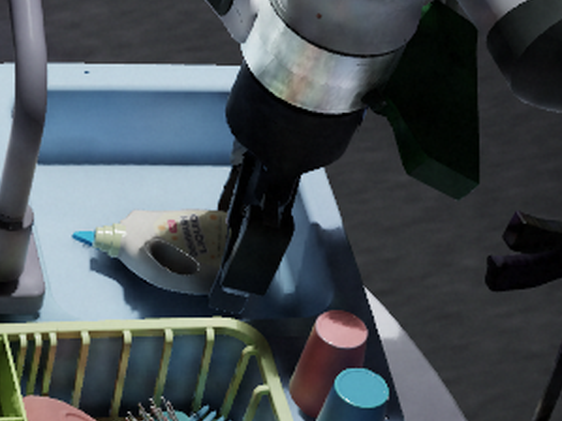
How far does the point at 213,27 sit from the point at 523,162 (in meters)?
0.407

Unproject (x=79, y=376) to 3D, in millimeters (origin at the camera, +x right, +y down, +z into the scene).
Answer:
(-115, 95, 1890)

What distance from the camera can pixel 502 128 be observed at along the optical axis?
3.941 m

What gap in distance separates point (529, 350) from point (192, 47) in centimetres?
57.9

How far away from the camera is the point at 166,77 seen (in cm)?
206.4

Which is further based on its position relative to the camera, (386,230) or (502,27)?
(386,230)

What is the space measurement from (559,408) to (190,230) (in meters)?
1.649

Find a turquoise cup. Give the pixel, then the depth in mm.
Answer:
[363, 405], 1808 mm

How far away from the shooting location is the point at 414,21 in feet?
6.078

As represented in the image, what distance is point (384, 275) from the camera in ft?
12.163

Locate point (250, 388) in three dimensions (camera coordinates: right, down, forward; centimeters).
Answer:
(-1.7, 10.3, 191.1)

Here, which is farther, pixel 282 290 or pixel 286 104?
pixel 282 290

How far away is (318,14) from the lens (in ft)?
5.993

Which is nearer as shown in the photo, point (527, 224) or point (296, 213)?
point (296, 213)

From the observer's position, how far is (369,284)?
12.109ft

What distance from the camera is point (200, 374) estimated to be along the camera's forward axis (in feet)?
6.278

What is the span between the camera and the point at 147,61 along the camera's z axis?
389.6 cm

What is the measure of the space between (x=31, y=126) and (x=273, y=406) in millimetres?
214
